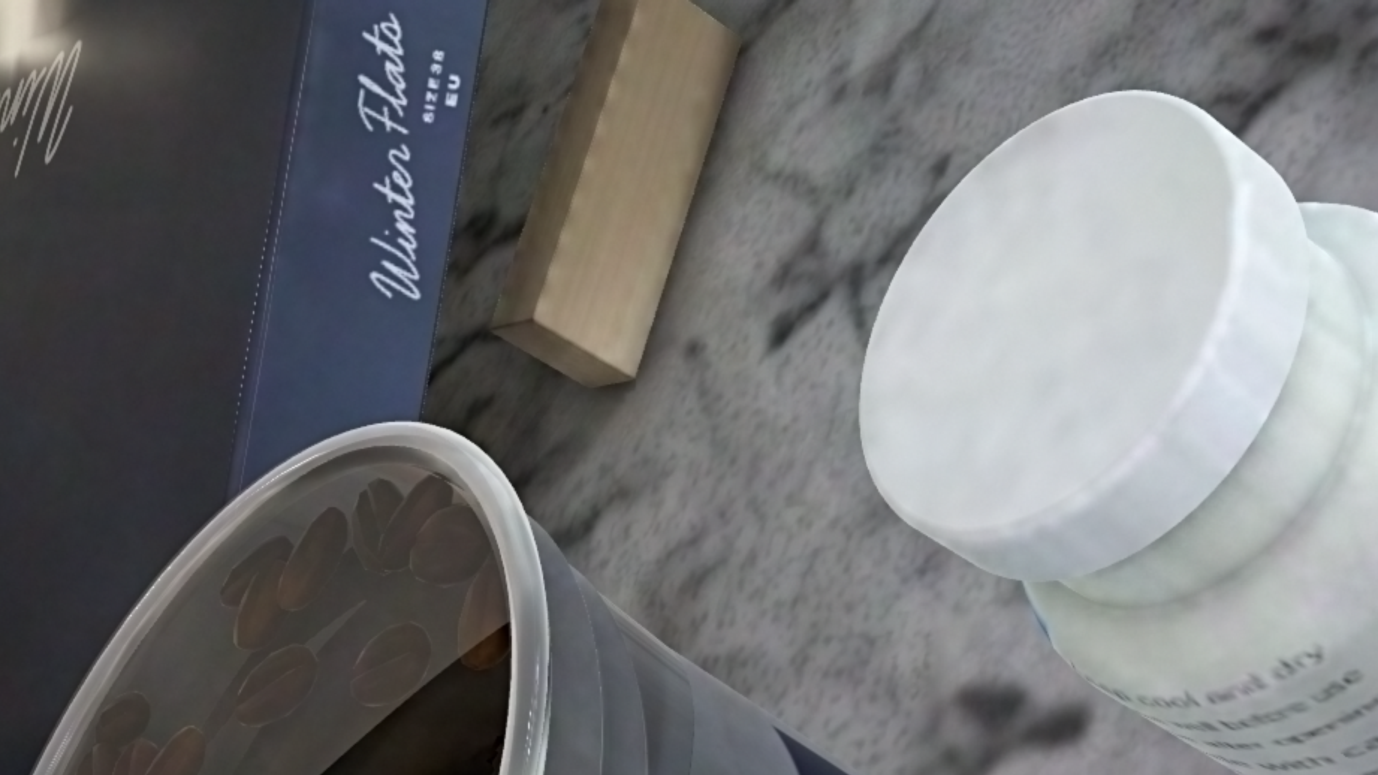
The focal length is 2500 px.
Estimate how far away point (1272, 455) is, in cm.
22.4
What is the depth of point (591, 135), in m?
0.468
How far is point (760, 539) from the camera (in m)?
0.418
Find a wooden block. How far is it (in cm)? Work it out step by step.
Position in the image: (635, 51)
Opposite edges: (545, 163), (688, 210)
Apparent size = sqrt((688 - 545)^2 + (210 - 163)^2) = 151 px
Real size: about 2.9 cm
Distance from the camera = focal length * real size / apparent size = 2500 * 2.9 / 151 = 48.0 cm
